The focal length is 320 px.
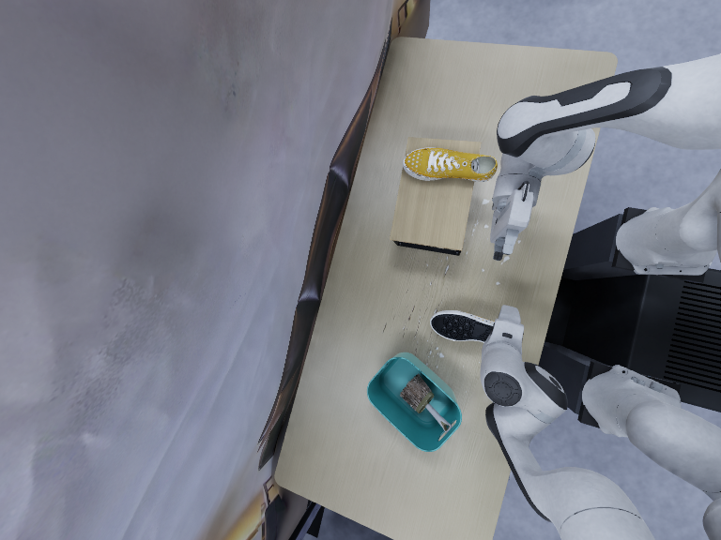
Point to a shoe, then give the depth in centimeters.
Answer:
[472,326], 89.0 centimeters

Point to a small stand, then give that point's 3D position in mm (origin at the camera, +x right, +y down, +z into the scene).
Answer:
(421, 205), at (170, -178, 887)

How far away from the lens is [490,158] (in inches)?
32.52

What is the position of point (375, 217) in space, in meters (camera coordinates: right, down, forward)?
(0.052, -0.176, 1.084)

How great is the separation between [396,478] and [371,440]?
135 mm

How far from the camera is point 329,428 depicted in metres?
1.069

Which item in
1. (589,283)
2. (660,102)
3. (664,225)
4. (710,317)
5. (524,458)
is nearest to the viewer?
(660,102)

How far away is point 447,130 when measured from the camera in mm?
1049

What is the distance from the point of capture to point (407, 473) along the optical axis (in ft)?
3.283

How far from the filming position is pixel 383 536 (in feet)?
5.616

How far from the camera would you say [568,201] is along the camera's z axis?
37.42 inches

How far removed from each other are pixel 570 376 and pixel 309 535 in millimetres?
1705

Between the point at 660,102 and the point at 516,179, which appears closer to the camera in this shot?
the point at 660,102

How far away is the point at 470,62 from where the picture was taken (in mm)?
1047

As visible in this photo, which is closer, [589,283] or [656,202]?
[589,283]

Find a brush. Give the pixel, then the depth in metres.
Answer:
(414, 388), 0.983 metres

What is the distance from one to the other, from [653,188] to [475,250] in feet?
4.008

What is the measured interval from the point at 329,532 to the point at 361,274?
1.611 meters

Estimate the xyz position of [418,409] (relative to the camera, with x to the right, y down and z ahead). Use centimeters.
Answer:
(17.1, 41.2, 94.7)

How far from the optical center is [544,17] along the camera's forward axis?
171.1 cm
